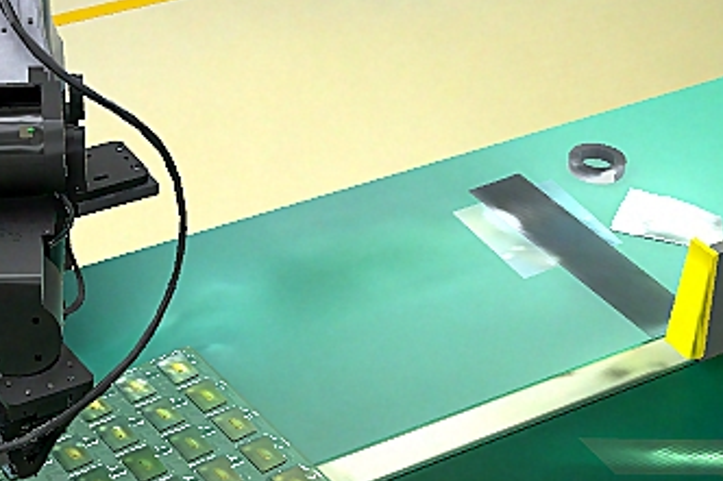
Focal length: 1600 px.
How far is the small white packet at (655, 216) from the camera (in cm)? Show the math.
Physical size: about 9.3 cm
Edge pixels: (618, 209), (722, 230)
Apparent size = sqrt((722 - 618)^2 + (230 - 209)^2) = 106 px
Distance = focal length * physical size / apparent size = 1600 * 9.3 / 106 = 140.4 cm
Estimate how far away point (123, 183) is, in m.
1.466
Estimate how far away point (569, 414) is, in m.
1.241
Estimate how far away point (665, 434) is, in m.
1.223
